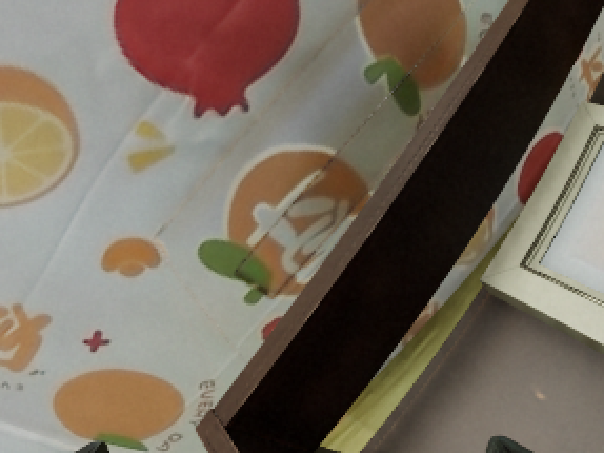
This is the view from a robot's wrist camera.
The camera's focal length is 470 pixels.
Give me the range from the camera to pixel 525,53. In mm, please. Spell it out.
two hundred five millimetres
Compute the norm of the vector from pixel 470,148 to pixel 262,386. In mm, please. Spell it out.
one hundred thirty-eight millimetres
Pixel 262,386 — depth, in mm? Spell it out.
one hundred eighty millimetres
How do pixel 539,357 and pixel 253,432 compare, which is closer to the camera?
pixel 253,432
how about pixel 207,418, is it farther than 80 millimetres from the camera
yes
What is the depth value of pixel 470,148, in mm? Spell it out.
two hundred two millimetres
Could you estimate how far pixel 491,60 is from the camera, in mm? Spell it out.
one hundred ninety-three millimetres
